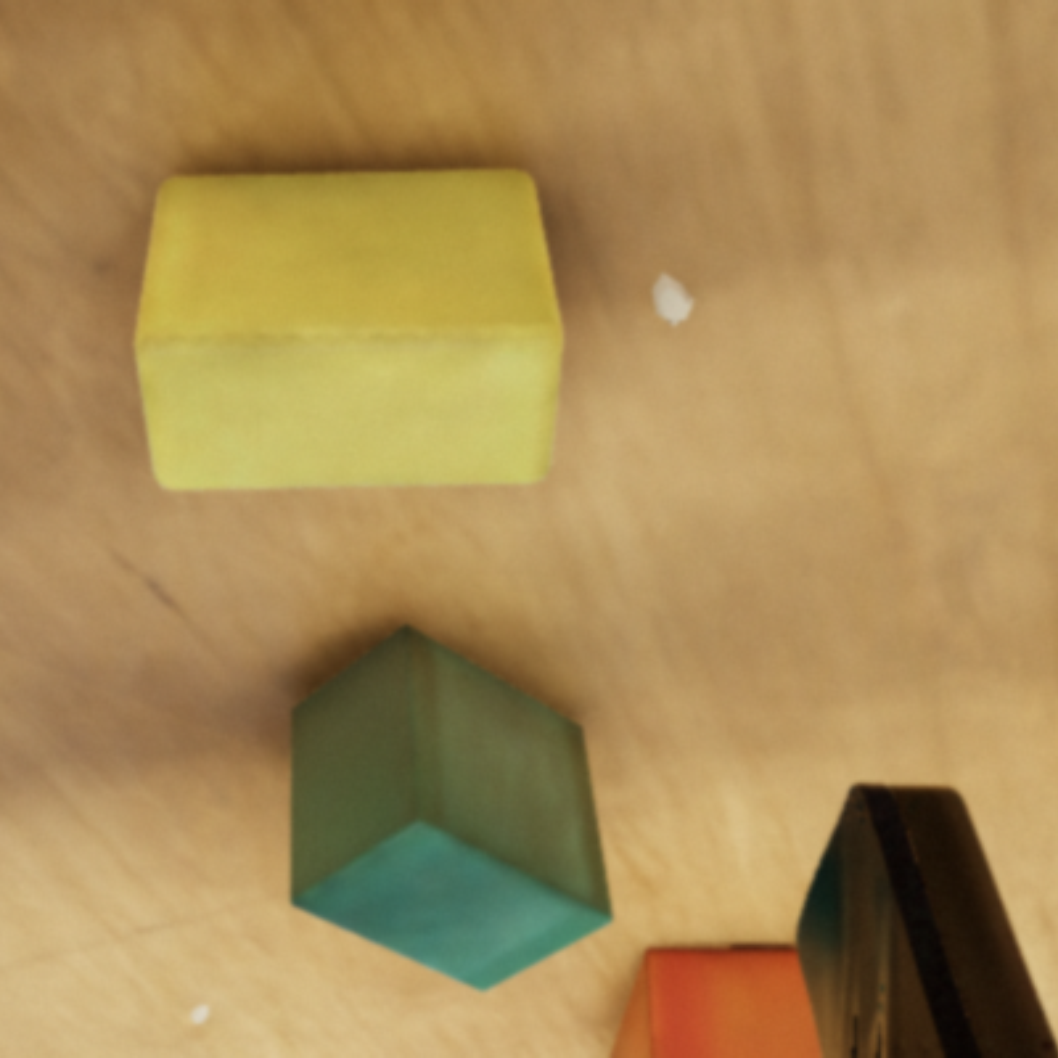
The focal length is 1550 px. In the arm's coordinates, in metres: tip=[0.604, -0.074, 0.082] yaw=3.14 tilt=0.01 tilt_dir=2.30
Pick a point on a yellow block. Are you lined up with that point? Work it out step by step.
Yellow block: pixel (392, 374)
Spot straight below the gripper: (346, 461)
Gap right in the image ≈ 0.004 m
Gap up in the image ≈ 0.011 m
Image right, in the arm's axes = (cos(yaw), sin(yaw)) = (cos(3.14), sin(3.14)) = (-1.000, 0.002)
Image up, in the arm's axes = (-sin(yaw), cos(yaw)) = (-0.002, -1.000)
Move = gap right · image right + gap up · image up = 0.004 · (-1.000, 0.002) + 0.011 · (-0.002, -1.000) = (-0.004, -0.011) m
Goal = tip + move = (0.604, -0.074) + (-0.004, -0.011) = (0.600, -0.085) m
Length of the move = √((-0.004)² + (-0.011)²) = 0.012 m
Lined up (within 0.02 m)? 0.012 < 0.02, so yes
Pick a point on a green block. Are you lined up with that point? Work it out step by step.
Green block: pixel (435, 794)
Spot straight below the gripper: (346, 461)
Gap right in the image ≈ 0.011 m
Gap up in the image ≈ -0.055 m
Image right, in the arm's axes = (cos(yaw), sin(yaw)) = (cos(3.14), sin(3.14)) = (-1.000, 0.002)
Image up, in the arm's axes = (-sin(yaw), cos(yaw)) = (-0.002, -1.000)
Move = gap right · image right + gap up · image up = 0.011 · (-1.000, 0.002) + (-0.055) · (-0.002, -1.000) = (-0.011, 0.055) m
Goal = tip + move = (0.604, -0.074) + (-0.011, 0.055) = (0.593, -0.019) m
Length of the move = √((-0.011)² + 0.055²) = 0.056 m
Lined up (within 0.02 m)? 0.056 ≥ 0.02, so no
